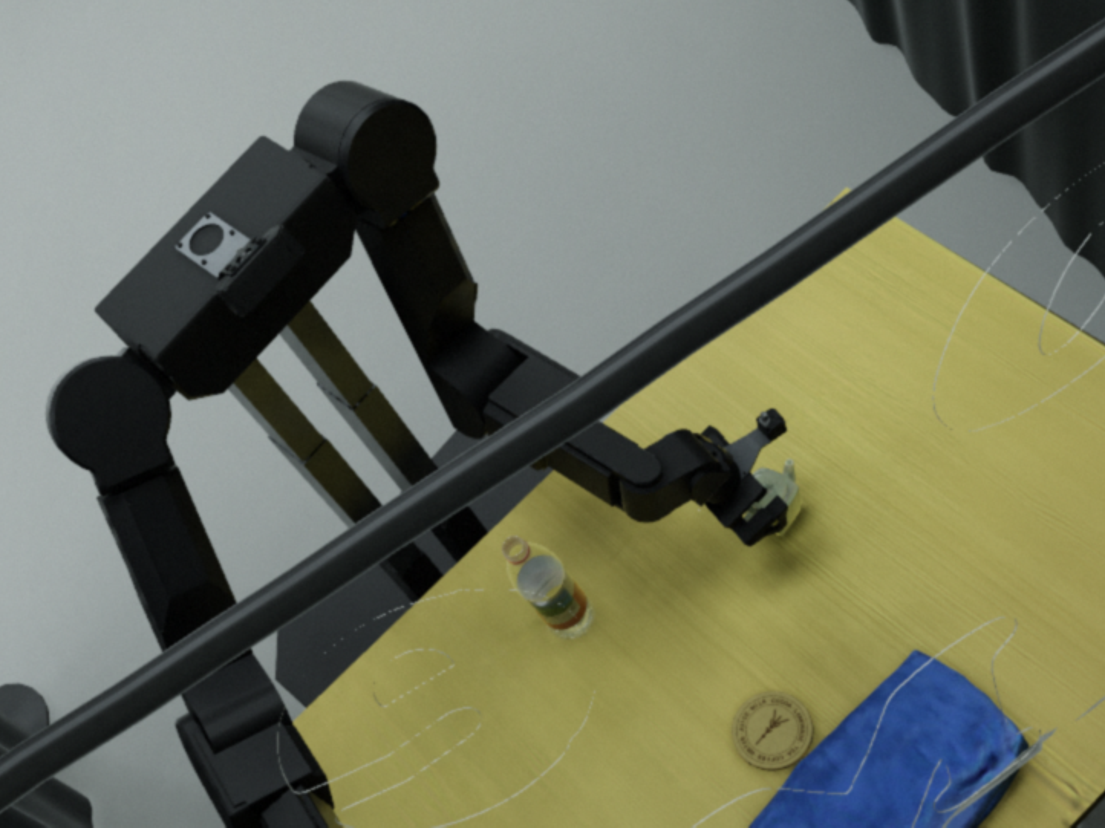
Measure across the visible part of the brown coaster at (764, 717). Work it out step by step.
Physical size ≈ 9.5 cm
Edges: (743, 759), (801, 702)
Size in pixels = √((801 − 743)² + (759 − 702)²) = 81 px
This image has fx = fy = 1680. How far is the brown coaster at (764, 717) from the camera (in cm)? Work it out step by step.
Distance = focal length × physical size / size in pixels = 1680 × 9.5 / 81 = 197.0 cm
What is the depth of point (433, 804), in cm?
207.3
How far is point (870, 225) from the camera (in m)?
0.787
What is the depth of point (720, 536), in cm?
212.8
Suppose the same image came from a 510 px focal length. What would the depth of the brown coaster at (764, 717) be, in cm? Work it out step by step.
Distance = focal length × physical size / size in pixels = 510 × 9.5 / 81 = 59.8 cm
